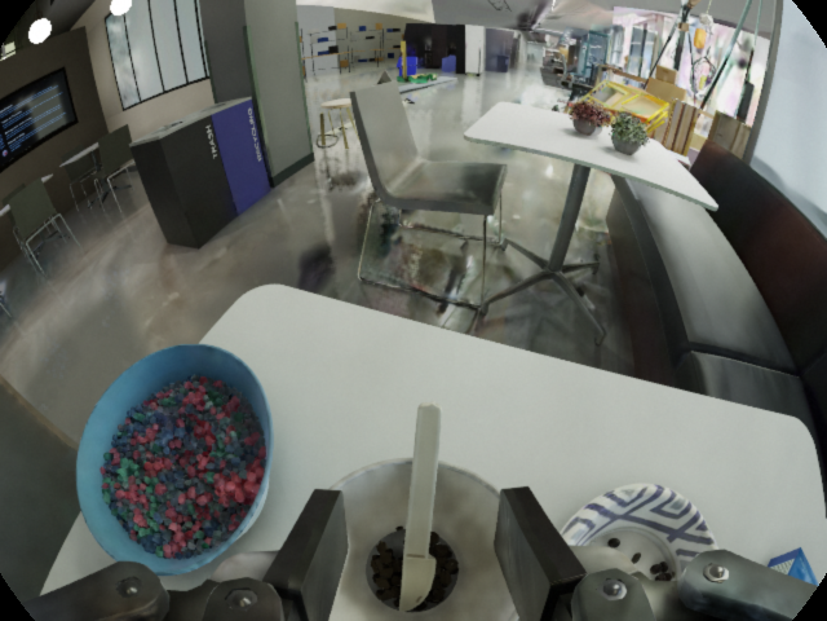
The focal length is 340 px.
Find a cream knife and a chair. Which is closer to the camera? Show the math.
Cream knife: at (419, 588), depth ≈ 13.7 cm
Chair: at (377, 110), depth ≈ 116.4 cm
Compare the depths: 13.7 < 116.4
Closer to the camera: cream knife
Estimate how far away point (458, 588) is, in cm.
15.5
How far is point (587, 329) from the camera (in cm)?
131.8
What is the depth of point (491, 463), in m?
0.232
